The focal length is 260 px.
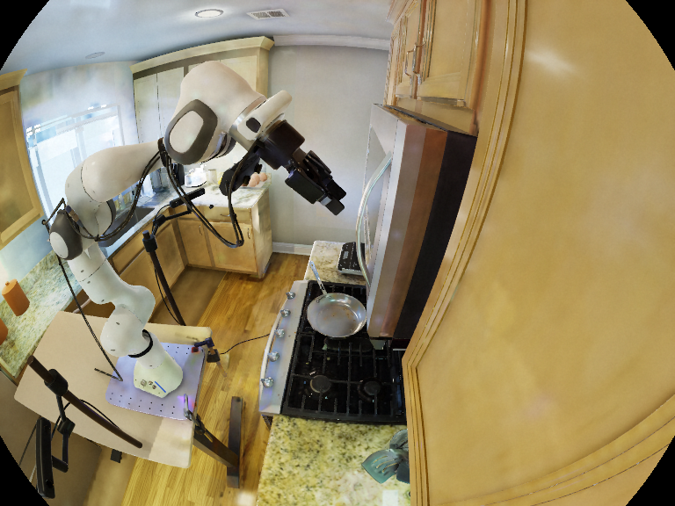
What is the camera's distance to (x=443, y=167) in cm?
30.9

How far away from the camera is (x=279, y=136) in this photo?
370mm

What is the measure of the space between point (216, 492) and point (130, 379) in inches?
40.46

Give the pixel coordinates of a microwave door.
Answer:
(373, 175)

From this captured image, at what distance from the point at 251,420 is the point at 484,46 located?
6.825ft

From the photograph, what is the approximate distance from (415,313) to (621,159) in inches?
16.32

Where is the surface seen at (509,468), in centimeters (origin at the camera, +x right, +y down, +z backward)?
(13.7, 17.2, -12.8)

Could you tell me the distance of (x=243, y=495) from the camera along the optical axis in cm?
106.1

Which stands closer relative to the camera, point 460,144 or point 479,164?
point 479,164

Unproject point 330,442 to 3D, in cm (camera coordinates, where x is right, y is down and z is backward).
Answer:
(-2.2, 64.6, -74.2)

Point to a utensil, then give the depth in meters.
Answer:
[381,477], 0.485 meters

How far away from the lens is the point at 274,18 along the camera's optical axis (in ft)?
4.255

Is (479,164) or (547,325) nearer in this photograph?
(547,325)

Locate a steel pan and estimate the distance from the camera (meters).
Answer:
[338, 318], 1.195 meters

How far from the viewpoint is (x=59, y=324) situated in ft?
2.729

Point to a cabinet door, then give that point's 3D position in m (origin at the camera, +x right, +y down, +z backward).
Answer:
(460, 67), at (0.190, -0.287, -0.307)

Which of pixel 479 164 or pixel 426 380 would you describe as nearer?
pixel 479 164

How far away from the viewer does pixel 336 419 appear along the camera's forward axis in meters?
0.807

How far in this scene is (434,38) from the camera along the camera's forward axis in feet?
1.338

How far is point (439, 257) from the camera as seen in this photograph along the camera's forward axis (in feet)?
1.274

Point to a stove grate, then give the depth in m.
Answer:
[298, 411], 0.818 m

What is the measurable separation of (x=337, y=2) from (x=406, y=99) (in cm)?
97.4
